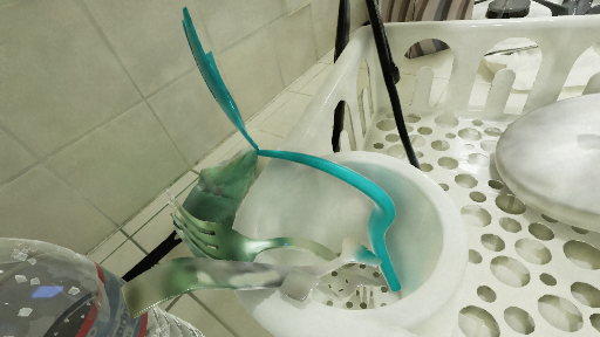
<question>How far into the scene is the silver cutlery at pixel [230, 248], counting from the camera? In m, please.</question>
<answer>Roughly 0.134 meters</answer>
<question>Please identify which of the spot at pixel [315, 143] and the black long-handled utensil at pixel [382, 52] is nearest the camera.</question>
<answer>The spot at pixel [315, 143]</answer>
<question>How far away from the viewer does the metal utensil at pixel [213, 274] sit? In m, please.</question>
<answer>Roughly 0.099 meters</answer>
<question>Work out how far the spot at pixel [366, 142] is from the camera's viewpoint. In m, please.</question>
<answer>Roughly 0.333 meters</answer>
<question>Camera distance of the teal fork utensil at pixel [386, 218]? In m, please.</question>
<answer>Roughly 0.177 meters</answer>
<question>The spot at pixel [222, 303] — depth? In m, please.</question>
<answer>Roughly 0.242 meters</answer>
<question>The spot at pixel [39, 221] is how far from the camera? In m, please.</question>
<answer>Roughly 0.263 meters</answer>
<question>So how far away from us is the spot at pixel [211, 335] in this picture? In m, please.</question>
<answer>Roughly 0.225 meters</answer>
